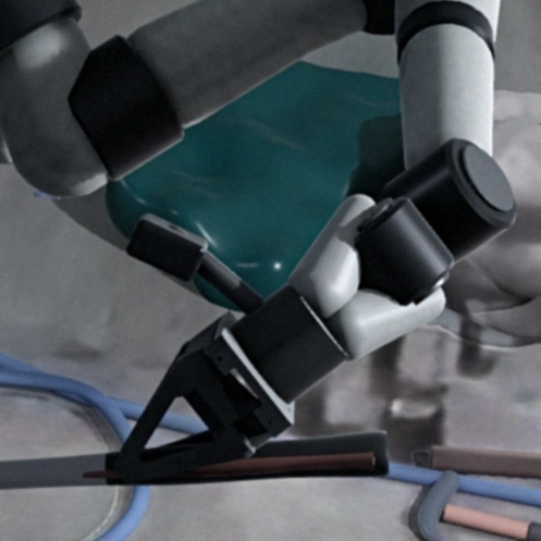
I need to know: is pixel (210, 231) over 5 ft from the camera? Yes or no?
Yes.
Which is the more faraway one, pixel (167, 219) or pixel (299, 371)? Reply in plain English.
Pixel (167, 219) is the farther one.
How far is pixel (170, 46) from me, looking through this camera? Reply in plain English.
Somewhere near 5 ft.
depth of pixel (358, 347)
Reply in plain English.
Estimated at 4 ft.
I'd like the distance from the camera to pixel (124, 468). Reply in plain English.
The depth is 4 ft.
